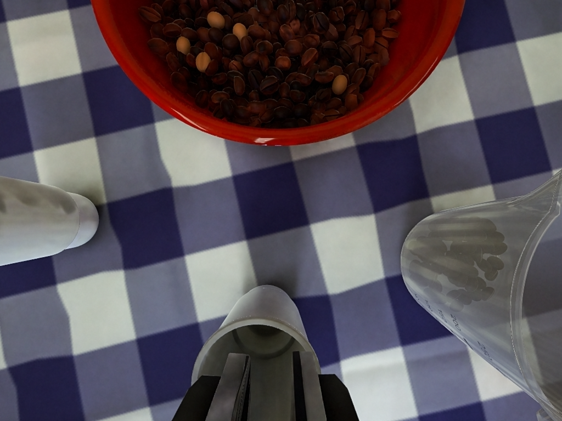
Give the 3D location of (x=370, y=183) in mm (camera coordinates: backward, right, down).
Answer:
(-156, 58, -17)

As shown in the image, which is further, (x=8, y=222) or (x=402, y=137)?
(x=402, y=137)

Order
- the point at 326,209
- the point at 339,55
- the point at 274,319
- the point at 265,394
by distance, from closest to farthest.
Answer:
1. the point at 274,319
2. the point at 265,394
3. the point at 339,55
4. the point at 326,209

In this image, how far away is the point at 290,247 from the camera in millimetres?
154

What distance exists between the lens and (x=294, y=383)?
0.055m

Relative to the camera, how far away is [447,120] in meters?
0.158

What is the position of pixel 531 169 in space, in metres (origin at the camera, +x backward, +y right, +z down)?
(-0.157, 0.163, -0.027)

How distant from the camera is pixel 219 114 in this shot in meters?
0.126

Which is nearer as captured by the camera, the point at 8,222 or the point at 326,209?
the point at 8,222

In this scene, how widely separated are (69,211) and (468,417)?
262 millimetres

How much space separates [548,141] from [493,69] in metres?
0.059

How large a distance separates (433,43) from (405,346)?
165mm

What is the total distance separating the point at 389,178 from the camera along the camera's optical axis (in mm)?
156

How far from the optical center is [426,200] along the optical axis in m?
0.156

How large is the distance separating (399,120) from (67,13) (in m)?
0.229

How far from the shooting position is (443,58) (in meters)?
0.159

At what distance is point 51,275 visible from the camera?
153 millimetres
